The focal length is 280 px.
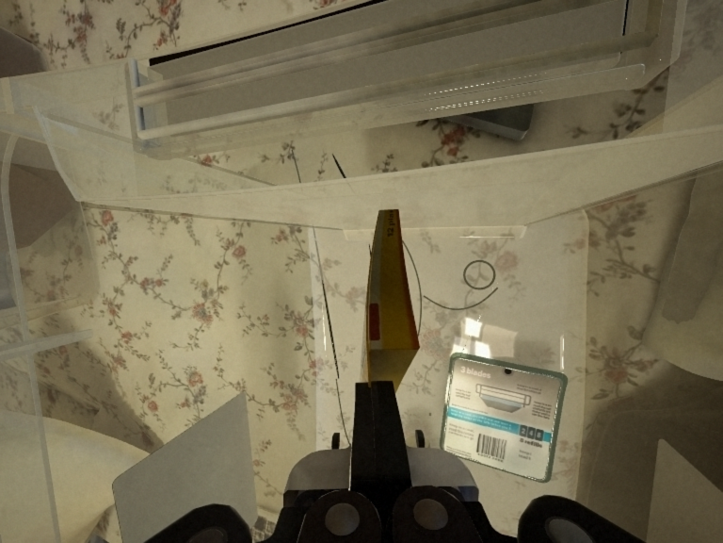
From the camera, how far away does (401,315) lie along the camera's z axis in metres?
0.097

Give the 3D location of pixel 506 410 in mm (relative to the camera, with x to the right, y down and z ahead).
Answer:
(142, 136, 276)

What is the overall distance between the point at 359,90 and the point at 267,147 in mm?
349

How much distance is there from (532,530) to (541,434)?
29.6 centimetres

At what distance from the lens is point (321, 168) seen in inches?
14.04

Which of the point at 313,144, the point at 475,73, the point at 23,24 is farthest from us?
the point at 23,24

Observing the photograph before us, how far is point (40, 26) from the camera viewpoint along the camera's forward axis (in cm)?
46.6

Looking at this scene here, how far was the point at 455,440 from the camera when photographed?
0.962 ft

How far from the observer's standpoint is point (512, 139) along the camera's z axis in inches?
11.21

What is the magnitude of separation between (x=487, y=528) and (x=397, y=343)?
0.161 feet

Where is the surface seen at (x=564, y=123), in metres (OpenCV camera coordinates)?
(0.192, -0.140, 0.268)

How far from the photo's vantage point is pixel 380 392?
0.258 ft

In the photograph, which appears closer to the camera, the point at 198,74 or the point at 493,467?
the point at 198,74

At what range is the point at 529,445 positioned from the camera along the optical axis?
271mm

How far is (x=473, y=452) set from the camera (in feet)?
0.943

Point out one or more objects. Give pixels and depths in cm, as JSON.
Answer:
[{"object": "yellow packet", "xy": [380, 349], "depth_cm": 9.0}]

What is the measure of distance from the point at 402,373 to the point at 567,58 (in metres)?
0.101

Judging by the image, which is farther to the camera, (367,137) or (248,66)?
(367,137)
